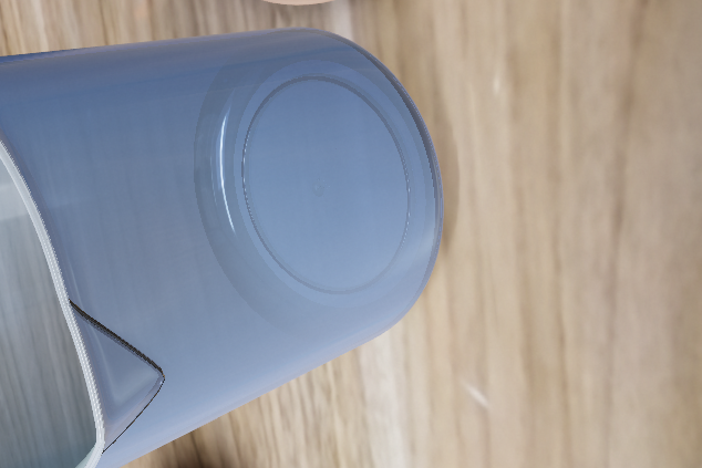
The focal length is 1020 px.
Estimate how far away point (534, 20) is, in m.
0.18
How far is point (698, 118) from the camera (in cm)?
16.2
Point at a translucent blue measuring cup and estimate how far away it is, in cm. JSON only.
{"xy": [213, 234], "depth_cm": 15.1}
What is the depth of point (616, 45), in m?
0.17
